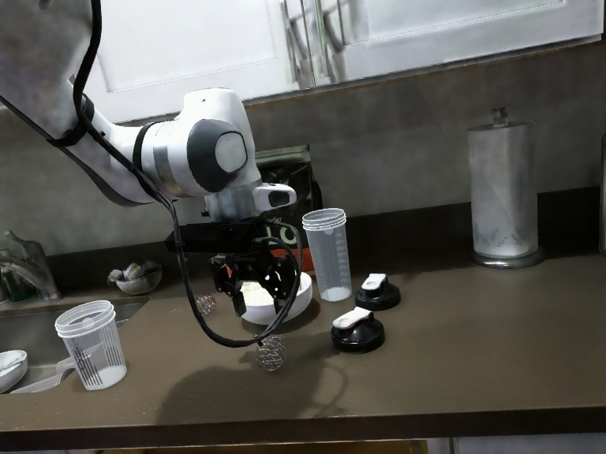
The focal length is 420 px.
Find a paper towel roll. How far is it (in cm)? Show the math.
Position in the image: (493, 229)
Endpoints: (501, 126), (509, 258)
Apparent size = √((509 - 501)² + (258 - 126)²) = 132 px
Actual size ≈ 28.6 cm
Distance = focal length · actual size / apparent size = 420 · 28.6 / 132 = 91.0 cm
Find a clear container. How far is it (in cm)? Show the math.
Position in the image: (94, 362)
Endpoints: (80, 305), (109, 386)
Apparent size = √((109 - 80)² + (386 - 305)²) = 86 px
Actual size ≈ 15.6 cm
Distance = focal length · actual size / apparent size = 420 · 15.6 / 86 = 76.2 cm
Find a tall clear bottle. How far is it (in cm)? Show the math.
Position in the image: (331, 243)
Endpoints: (322, 209), (334, 301)
Apparent size = √((334 - 322)² + (301 - 209)²) = 93 px
Actual size ≈ 20.2 cm
Distance = focal length · actual size / apparent size = 420 · 20.2 / 93 = 91.2 cm
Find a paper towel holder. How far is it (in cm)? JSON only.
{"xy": [505, 264], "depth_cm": 90.7}
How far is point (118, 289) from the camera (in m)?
1.208
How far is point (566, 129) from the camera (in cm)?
101.0
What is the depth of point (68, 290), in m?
1.279
